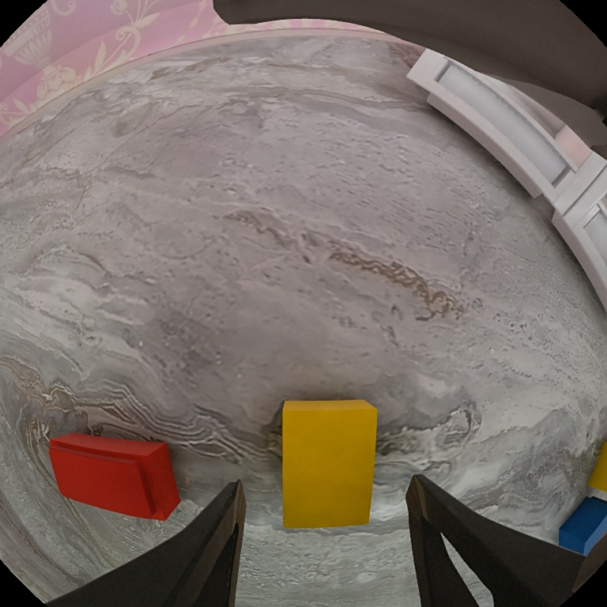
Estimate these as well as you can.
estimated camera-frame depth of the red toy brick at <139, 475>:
0.08 m.
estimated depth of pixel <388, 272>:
0.12 m.
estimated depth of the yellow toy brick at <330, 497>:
0.08 m.
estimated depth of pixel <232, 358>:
0.11 m.
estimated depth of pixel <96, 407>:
0.10 m.
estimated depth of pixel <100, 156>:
0.13 m.
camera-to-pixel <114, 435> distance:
0.10 m.
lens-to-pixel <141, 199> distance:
0.12 m.
